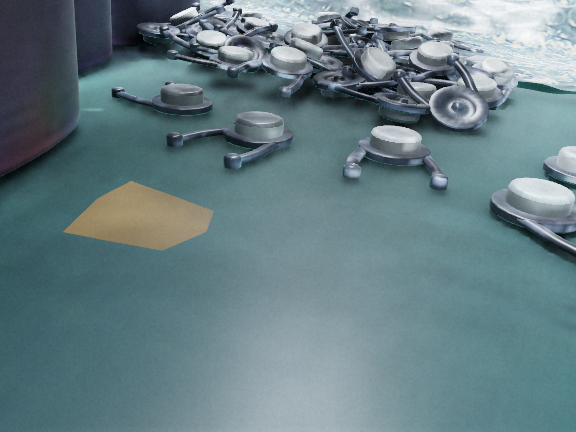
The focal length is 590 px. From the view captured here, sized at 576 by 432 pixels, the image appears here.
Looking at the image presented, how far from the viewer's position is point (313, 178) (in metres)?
0.121

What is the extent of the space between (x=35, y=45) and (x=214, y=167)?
1.60 inches

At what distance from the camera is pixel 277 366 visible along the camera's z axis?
2.59 inches

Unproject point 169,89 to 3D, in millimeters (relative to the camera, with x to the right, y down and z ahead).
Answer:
(-32, -34, 156)

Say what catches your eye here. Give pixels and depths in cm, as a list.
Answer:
- small round component [549, 199]: 10.4 cm
- plastic component [372, 58]: 18.4 cm

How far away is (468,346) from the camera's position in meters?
0.072

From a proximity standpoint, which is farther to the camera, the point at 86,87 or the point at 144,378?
the point at 86,87

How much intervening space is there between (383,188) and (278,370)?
6.2 cm

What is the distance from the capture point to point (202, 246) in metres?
0.090

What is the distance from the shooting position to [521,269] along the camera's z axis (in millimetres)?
92

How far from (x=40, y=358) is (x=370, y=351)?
37 millimetres

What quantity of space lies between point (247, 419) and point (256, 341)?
1.3 cm

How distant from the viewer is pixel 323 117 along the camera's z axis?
0.166 metres

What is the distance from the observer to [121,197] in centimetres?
10.4

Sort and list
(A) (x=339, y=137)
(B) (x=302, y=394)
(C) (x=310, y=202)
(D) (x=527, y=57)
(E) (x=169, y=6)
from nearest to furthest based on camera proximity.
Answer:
1. (B) (x=302, y=394)
2. (C) (x=310, y=202)
3. (A) (x=339, y=137)
4. (E) (x=169, y=6)
5. (D) (x=527, y=57)

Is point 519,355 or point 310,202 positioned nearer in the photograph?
point 519,355

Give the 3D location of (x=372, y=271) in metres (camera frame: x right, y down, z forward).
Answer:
(0.013, 0.008, 0.088)

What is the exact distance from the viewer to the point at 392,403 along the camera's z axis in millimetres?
62
